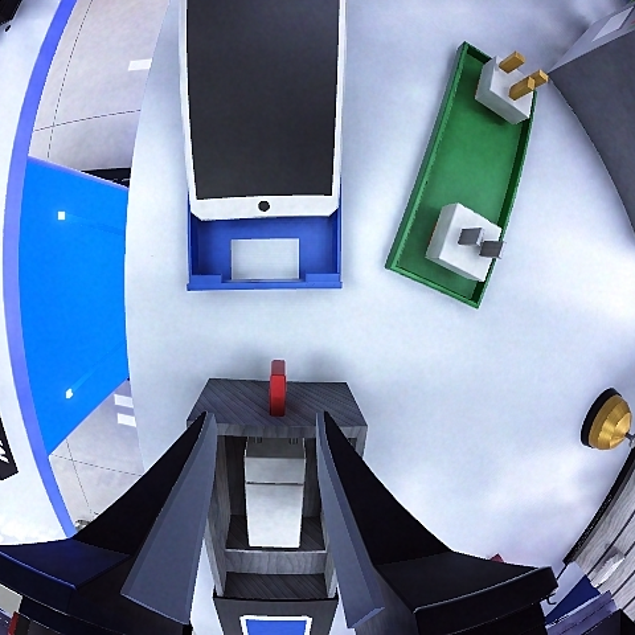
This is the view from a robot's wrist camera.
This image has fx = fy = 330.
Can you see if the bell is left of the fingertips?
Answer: no
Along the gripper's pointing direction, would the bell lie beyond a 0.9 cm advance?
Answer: yes
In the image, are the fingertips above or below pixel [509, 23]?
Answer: below
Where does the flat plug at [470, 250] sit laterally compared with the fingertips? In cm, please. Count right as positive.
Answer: 8.3
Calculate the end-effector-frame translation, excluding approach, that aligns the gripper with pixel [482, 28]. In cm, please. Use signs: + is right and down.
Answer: (12.2, -17.1)
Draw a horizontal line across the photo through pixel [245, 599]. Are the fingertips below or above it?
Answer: above
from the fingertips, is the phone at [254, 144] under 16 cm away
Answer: yes
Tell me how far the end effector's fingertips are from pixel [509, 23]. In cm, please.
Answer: 26.5
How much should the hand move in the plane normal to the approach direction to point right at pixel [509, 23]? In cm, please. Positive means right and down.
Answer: (14.8, -18.6)
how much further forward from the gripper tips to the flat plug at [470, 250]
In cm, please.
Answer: 4.5
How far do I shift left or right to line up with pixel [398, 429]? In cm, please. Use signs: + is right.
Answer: 6.5
